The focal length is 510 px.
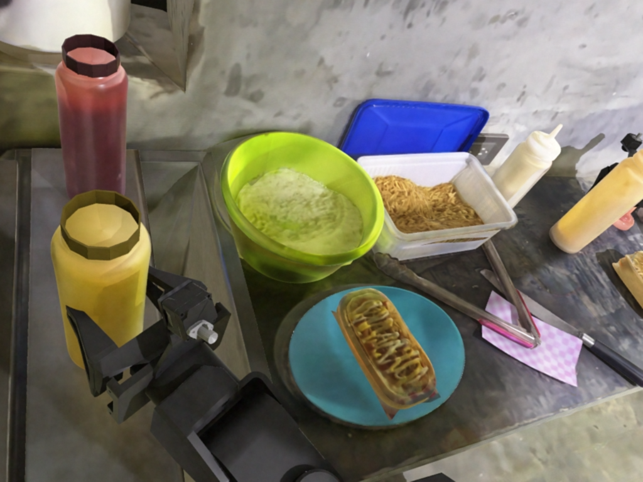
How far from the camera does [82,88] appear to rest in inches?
18.81

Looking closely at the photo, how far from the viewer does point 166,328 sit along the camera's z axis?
0.327 m

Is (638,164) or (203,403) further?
(638,164)

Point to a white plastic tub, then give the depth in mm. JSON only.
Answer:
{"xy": [473, 184], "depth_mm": 933}

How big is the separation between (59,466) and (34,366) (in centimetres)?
9.8

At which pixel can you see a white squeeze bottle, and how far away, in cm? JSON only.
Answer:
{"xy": [522, 164], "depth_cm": 84.9}

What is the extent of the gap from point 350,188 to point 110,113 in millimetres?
407

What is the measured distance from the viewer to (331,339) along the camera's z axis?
711 millimetres

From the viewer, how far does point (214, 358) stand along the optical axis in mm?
382

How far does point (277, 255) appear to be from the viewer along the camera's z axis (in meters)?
0.649

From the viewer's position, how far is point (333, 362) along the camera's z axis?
69.1cm

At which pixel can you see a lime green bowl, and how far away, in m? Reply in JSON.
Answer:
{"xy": [305, 154], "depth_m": 0.820}

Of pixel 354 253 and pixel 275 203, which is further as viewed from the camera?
pixel 275 203

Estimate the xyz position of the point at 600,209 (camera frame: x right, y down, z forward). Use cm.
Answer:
(50.7, -5.6, 91.9)

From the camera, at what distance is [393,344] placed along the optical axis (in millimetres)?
677

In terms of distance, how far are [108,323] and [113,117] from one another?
23.0 cm

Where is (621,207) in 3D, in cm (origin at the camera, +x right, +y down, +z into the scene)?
(53.4, -6.0, 89.9)

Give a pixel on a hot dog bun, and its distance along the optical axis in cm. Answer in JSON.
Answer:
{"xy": [368, 332], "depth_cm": 67.8}

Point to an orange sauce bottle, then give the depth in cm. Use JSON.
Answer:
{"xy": [603, 196], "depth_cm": 90.8}

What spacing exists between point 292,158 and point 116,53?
0.365m

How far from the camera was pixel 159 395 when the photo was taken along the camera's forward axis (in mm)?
363

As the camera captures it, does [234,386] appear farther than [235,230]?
No

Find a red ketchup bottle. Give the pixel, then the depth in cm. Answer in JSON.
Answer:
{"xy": [97, 150], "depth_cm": 53.5}
